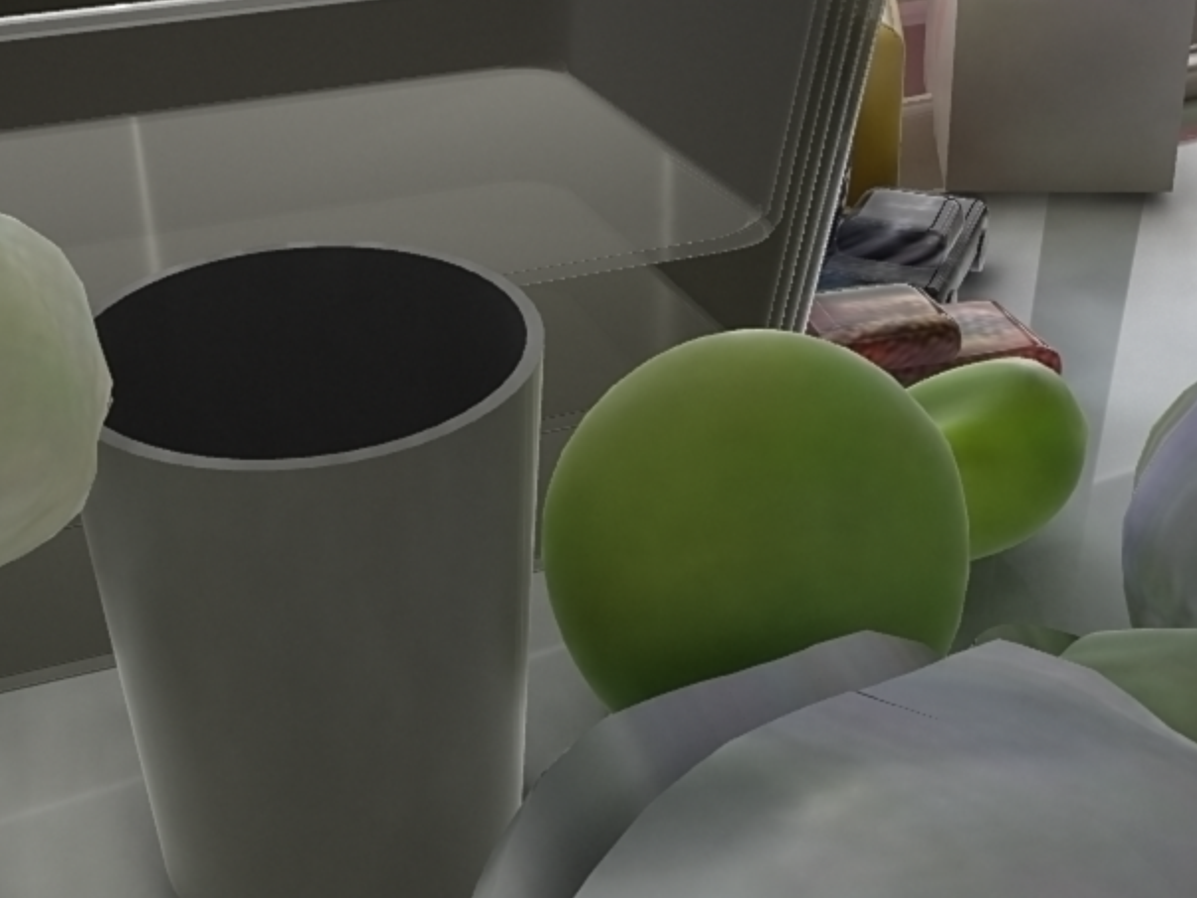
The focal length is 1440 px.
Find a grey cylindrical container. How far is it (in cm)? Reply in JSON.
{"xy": [383, 460], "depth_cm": 14.6}
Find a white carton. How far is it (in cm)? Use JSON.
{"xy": [1013, 108], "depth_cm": 39.0}
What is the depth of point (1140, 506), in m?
0.189
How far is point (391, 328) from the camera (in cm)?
19.7
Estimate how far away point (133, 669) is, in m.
0.169
